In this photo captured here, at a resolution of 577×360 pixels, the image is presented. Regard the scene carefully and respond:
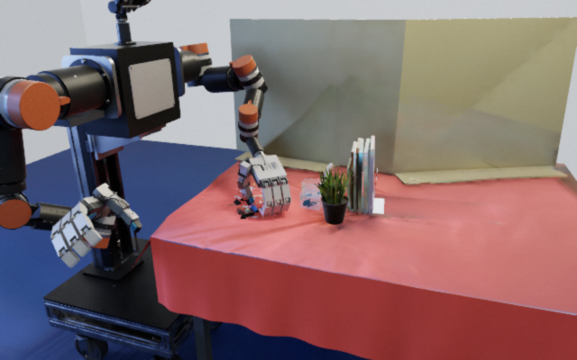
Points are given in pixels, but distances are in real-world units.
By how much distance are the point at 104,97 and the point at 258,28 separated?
2.776ft

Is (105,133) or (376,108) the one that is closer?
(105,133)

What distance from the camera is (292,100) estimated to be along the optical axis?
196.0cm

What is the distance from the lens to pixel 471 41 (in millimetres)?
1728

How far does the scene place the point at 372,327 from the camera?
1192 mm

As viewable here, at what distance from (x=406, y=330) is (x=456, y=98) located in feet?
3.429

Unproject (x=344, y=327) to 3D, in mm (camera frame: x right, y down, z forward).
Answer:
(158, 414, 1225)

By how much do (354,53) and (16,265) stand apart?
2.290 meters

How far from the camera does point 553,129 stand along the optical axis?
74.54 inches

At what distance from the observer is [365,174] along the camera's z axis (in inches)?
57.14

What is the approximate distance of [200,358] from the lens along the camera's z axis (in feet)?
5.292

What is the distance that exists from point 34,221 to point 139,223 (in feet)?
1.029

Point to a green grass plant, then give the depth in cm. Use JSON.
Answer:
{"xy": [335, 207], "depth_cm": 140.3}

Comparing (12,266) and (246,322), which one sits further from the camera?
(12,266)

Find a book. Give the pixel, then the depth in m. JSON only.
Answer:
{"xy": [361, 173], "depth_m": 1.455}

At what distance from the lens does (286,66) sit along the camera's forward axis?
1918 millimetres

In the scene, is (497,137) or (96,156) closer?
(96,156)

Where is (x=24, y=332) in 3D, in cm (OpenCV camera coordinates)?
(-123.7, 71.7, 204.7)

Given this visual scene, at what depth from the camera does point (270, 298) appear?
1.276m
